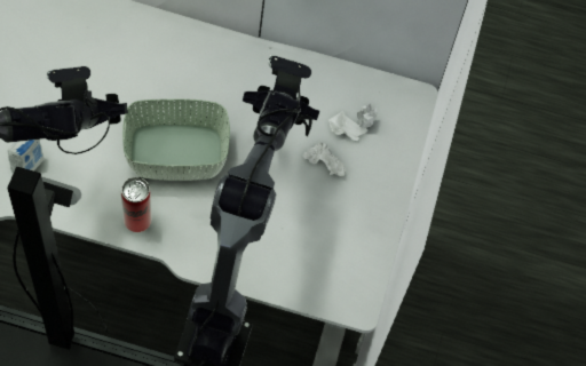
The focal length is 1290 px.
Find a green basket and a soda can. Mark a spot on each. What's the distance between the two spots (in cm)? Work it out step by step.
Green basket: pixel (161, 158), depth: about 267.4 cm
Soda can: pixel (137, 220), depth: about 253.7 cm
Gap in the image plane: about 12.8 cm
Depth gap = 267.4 - 253.7 = 13.7 cm
Straight-line distance = sqrt(gap in the image plane^2 + depth gap^2) = sqrt(12.8^2 + 13.7^2) = 18.7 cm
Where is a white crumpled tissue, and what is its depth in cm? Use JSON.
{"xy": [366, 116], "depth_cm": 270.1}
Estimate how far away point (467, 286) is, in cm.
341.5
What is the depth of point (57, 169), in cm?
264.7
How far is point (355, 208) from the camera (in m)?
2.66
